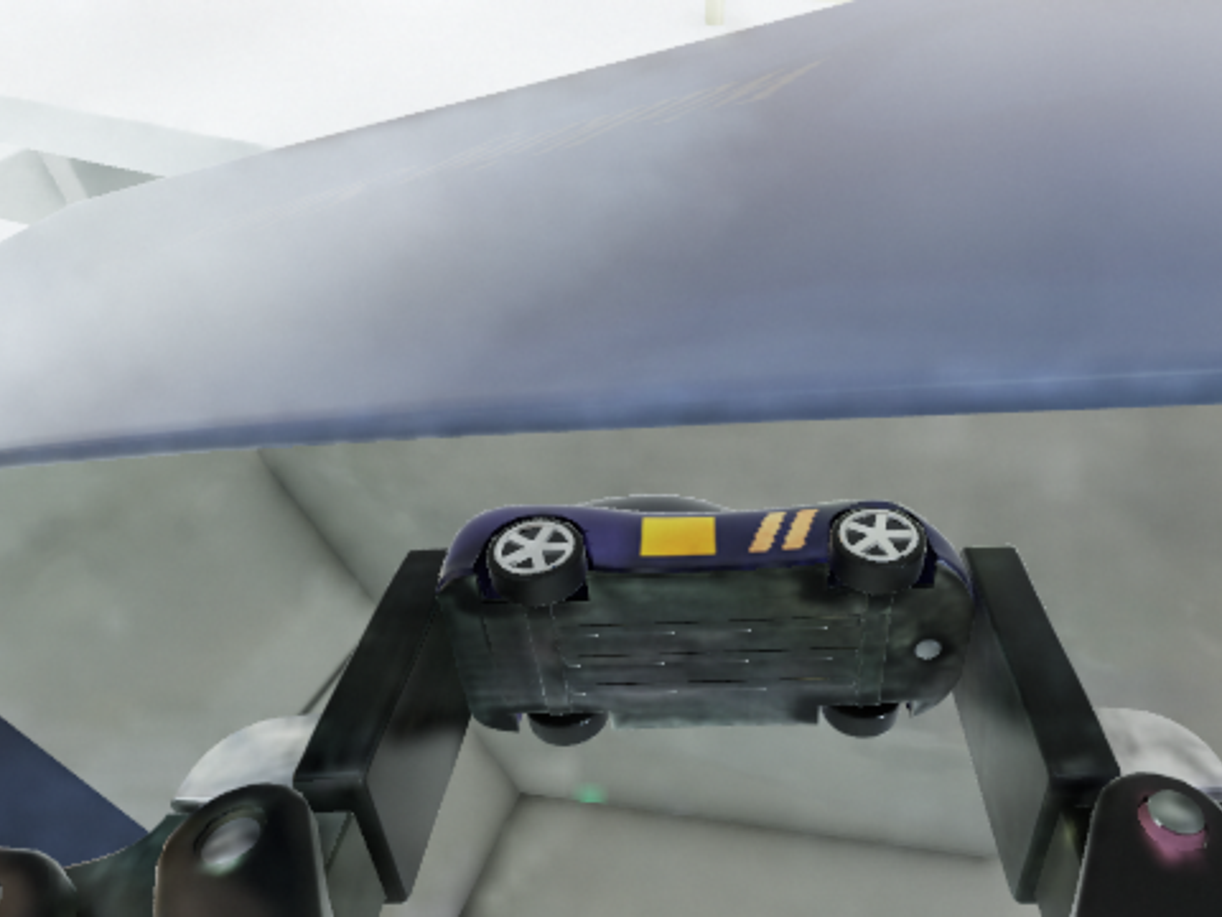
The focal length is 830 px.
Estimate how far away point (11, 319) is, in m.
0.117
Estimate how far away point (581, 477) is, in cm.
21.6
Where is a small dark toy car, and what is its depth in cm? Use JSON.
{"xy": [538, 640], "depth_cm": 10.3}
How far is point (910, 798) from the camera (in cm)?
27.0
